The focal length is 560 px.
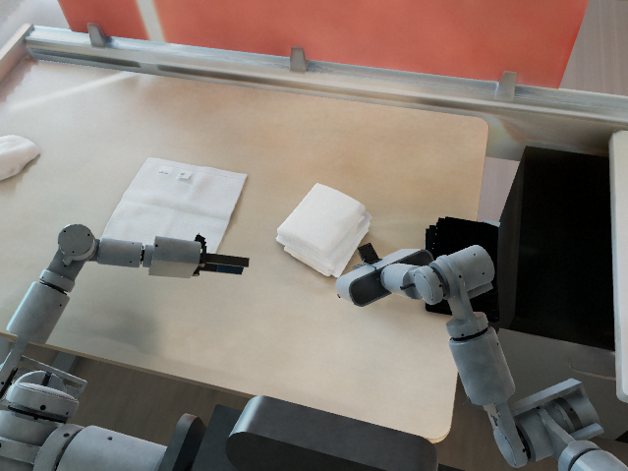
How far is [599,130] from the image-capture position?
156.7 centimetres

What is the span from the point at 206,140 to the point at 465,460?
1.26 meters

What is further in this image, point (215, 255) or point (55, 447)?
point (215, 255)

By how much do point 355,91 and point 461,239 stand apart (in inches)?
25.78

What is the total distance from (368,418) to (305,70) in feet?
3.39

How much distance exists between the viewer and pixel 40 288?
998mm

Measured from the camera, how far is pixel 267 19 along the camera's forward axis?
1.60 m

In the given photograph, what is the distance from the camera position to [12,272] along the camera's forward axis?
137.9 centimetres

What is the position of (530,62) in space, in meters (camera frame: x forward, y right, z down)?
(1.497, 0.574, -0.459)

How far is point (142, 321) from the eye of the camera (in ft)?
4.21

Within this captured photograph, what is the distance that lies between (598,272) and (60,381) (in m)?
1.21

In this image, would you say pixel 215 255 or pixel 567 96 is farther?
pixel 567 96

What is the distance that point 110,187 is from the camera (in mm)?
1525

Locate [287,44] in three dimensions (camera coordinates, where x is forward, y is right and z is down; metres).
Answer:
(1.654, -0.078, -0.559)

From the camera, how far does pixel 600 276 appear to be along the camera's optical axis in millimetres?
1373

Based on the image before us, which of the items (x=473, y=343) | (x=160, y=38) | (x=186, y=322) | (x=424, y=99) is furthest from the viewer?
(x=160, y=38)

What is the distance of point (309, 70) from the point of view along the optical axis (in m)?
1.69
